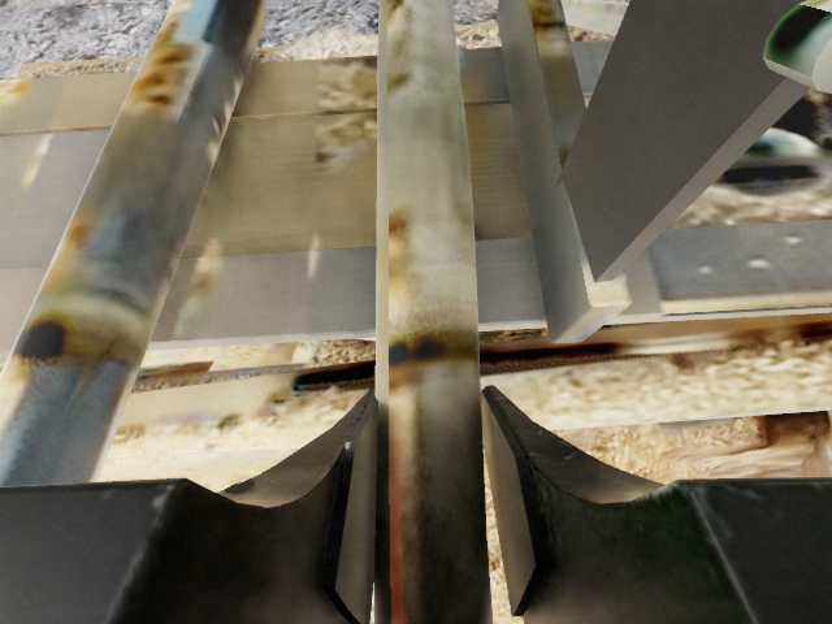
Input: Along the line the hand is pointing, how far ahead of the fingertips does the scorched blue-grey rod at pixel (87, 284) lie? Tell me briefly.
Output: 2.4 centimetres more.
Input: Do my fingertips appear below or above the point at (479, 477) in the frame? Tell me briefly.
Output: The fingertips appear above the point at (479, 477) in the frame.
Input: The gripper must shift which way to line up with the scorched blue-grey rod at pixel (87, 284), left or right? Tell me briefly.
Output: Left for the scorched blue-grey rod at pixel (87, 284).
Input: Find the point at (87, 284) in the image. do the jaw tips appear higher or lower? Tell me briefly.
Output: The jaw tips are lower in the image.
